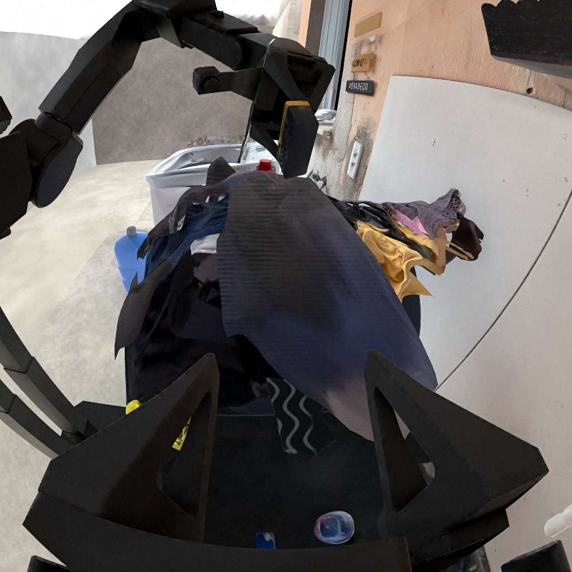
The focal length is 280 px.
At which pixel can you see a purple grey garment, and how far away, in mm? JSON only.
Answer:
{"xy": [424, 218], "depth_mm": 362}

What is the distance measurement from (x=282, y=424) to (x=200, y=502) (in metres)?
0.23

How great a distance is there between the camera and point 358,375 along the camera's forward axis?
0.838 ft

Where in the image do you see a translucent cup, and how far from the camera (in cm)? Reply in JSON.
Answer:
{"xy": [336, 523], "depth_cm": 41.8}

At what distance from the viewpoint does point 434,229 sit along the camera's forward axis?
1.150 ft

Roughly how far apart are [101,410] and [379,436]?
1237mm

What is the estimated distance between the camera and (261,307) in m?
0.32

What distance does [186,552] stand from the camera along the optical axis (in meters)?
0.03

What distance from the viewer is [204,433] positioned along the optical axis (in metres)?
0.09

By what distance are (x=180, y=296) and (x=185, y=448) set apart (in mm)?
314

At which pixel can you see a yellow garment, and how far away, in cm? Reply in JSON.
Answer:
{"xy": [395, 250], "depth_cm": 36.0}

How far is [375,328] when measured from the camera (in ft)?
0.94

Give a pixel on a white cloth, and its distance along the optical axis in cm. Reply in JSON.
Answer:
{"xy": [209, 246], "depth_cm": 38.0}

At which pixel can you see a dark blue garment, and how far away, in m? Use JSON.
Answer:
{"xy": [215, 218], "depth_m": 0.422}

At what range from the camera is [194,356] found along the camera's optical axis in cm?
34.7

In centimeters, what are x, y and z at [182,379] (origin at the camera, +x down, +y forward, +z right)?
(3.0, 8.2, -3.3)

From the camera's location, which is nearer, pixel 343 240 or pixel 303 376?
pixel 303 376

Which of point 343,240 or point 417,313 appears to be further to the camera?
point 417,313

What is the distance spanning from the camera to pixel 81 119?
31.3cm

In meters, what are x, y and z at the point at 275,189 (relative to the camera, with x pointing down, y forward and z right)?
(-0.144, 0.404, -0.016)

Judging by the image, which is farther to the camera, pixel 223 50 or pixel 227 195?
pixel 227 195

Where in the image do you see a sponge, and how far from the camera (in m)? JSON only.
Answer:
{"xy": [287, 153], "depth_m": 0.222}

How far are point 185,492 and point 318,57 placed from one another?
1.151 feet
